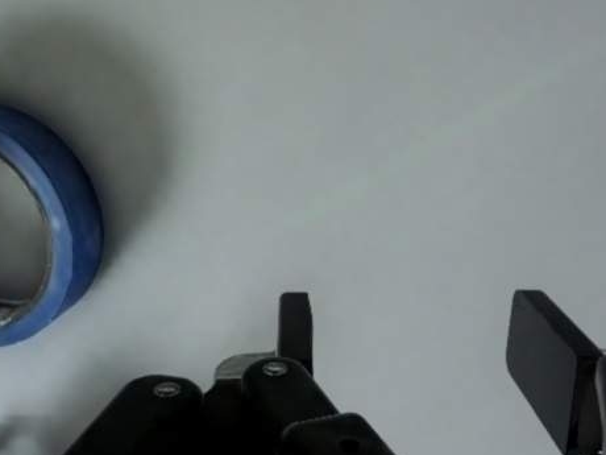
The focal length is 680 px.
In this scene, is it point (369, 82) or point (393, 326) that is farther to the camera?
point (393, 326)

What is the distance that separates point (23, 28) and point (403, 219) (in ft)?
0.525

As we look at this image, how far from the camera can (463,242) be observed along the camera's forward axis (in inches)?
9.74

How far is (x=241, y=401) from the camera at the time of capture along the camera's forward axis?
12.0cm

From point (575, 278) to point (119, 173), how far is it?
175 millimetres

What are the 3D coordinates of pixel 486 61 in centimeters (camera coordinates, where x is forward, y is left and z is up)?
(22.8, -6.1, 5.5)

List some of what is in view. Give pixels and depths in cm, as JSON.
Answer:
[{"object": "blue tape roll", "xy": [52, 194], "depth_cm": 24.8}]

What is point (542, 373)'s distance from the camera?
0.481 feet

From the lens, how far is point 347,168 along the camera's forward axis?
24.8cm

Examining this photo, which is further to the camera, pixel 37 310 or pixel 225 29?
pixel 37 310

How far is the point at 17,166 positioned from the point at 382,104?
0.133m

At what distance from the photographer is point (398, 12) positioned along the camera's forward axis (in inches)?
9.04

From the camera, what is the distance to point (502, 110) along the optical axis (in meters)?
0.232

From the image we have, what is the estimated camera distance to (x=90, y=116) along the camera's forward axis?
26.4 cm

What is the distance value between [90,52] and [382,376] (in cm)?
16.7

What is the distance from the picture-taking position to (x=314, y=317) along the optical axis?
0.268 metres

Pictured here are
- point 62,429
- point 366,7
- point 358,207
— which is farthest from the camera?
point 62,429

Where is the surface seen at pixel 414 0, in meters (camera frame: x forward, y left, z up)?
(0.228, -0.037, 0.075)
